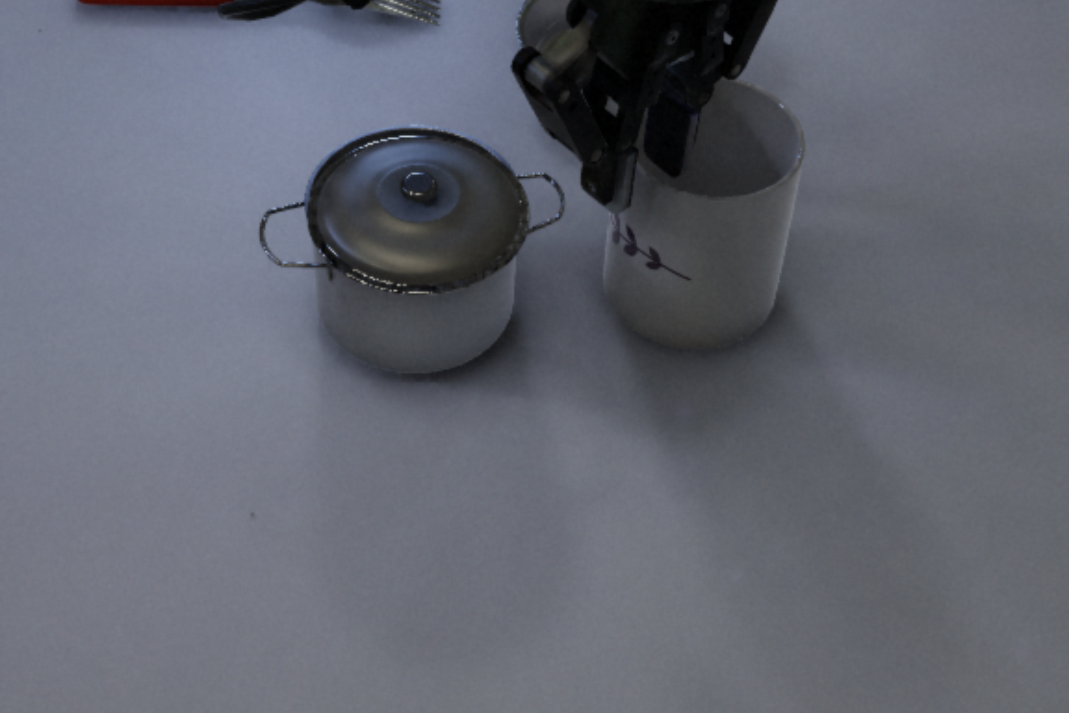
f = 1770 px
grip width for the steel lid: 96 mm
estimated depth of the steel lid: 751 mm
